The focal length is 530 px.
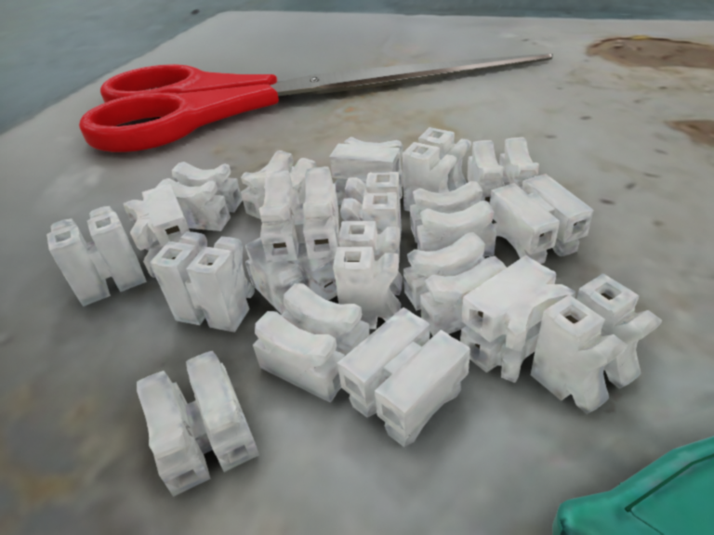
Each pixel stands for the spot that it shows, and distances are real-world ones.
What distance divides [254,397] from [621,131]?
15.3 cm

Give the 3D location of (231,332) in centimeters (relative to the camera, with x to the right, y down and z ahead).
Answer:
(-3.0, 1.6, 12.8)

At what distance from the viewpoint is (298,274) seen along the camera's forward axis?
0.12 m

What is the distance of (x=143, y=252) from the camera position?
156 millimetres

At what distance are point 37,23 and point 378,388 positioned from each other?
1.315 feet

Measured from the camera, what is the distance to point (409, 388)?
95 millimetres

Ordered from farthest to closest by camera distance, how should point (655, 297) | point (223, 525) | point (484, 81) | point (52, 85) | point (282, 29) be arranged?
point (282, 29) > point (52, 85) > point (484, 81) > point (655, 297) > point (223, 525)

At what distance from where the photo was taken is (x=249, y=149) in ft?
0.65

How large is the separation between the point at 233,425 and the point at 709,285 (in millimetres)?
113

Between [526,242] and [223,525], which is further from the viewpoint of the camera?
[526,242]

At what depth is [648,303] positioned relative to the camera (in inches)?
4.86

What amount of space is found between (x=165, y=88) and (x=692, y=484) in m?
0.22

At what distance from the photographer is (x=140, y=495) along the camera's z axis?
9.9 centimetres

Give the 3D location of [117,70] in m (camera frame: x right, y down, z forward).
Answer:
(-0.124, -0.103, 0.277)

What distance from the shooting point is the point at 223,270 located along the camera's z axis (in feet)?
0.39

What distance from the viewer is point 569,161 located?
0.17 meters

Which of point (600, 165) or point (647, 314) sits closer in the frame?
point (647, 314)
